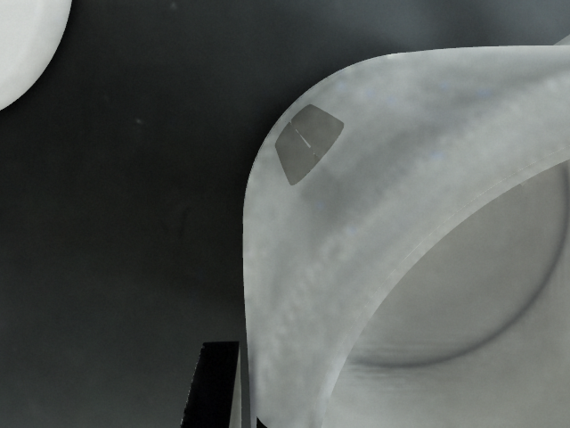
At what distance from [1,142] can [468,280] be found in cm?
20.8

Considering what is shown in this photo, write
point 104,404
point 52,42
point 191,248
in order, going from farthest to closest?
point 104,404, point 191,248, point 52,42

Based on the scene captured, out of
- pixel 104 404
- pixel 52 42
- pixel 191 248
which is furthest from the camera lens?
pixel 104 404

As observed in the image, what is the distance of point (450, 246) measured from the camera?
21.1 cm

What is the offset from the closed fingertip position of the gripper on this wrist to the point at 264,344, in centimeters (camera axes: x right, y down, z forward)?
(0.4, -1.3, -2.0)

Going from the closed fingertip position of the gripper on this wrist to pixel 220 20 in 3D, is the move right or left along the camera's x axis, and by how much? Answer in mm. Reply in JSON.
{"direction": "left", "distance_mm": 19}

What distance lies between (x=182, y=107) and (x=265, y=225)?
0.117m

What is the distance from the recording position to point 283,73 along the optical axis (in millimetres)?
214

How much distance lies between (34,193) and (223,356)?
16.9cm

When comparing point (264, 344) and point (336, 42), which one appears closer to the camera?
point (264, 344)

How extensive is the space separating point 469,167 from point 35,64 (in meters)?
0.189

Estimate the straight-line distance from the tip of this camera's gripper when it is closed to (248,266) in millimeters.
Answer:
36

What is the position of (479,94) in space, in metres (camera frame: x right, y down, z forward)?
(0.028, -0.017, 0.075)

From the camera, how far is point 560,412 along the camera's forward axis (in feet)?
0.564

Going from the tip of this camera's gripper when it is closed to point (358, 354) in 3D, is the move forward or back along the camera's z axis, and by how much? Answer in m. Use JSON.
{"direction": "forward", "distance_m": 0.122}

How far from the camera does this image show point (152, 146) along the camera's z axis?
0.220 meters

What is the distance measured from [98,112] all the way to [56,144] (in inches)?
0.93

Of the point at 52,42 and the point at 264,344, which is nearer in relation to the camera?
the point at 264,344

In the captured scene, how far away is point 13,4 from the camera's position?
18.6cm

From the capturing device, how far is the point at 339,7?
208mm

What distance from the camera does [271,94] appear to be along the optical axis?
216 millimetres

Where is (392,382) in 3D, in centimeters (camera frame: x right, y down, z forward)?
(4.4, 6.9, 21.2)

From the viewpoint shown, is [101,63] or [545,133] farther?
[101,63]

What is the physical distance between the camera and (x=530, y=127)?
6.4 centimetres

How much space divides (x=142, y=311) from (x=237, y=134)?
0.314 feet

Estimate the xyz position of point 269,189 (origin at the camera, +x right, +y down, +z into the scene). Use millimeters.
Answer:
(-4, -6, 131)

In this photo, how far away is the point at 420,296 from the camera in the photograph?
217mm
